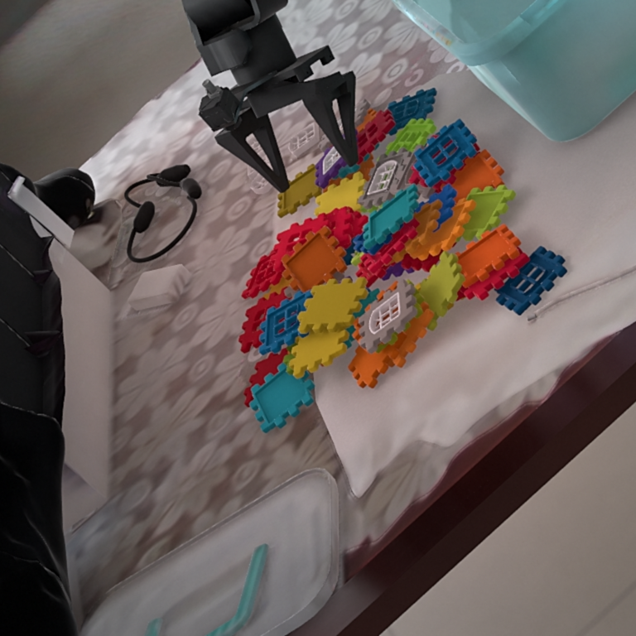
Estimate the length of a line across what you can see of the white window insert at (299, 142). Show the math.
Real size ≈ 3.4 cm
Edges: (289, 150), (318, 129)
Apparent size = √((318 − 289)² + (150 − 129)²) = 36 px
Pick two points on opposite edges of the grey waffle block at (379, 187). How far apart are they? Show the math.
Real size ≈ 5.5 cm
Edges: (371, 208), (395, 151)
Apparent size = √((395 − 371)² + (208 − 151)²) = 62 px
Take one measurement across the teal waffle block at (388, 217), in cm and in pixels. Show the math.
Real size ≈ 5.7 cm
Edges: (363, 238), (418, 195)
Apparent size = √((418 − 363)² + (238 − 195)²) = 70 px
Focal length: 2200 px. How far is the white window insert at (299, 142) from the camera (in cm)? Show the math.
Depth = focal length × real size / apparent size = 2200 × 3.4 / 36 = 207.8 cm
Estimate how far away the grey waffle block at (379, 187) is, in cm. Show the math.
Depth = focal length × real size / apparent size = 2200 × 5.5 / 62 = 195.2 cm
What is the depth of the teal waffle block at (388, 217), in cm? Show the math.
Depth = focal length × real size / apparent size = 2200 × 5.7 / 70 = 179.1 cm
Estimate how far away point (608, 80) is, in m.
1.734
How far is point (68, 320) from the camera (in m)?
2.020
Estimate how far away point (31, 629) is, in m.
1.669
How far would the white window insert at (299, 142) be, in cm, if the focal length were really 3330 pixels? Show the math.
Depth = focal length × real size / apparent size = 3330 × 3.4 / 36 = 314.5 cm
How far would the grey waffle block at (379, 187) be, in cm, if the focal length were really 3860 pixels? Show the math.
Depth = focal length × real size / apparent size = 3860 × 5.5 / 62 = 342.4 cm
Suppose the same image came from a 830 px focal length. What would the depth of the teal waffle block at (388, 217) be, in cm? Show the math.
Depth = focal length × real size / apparent size = 830 × 5.7 / 70 = 67.6 cm
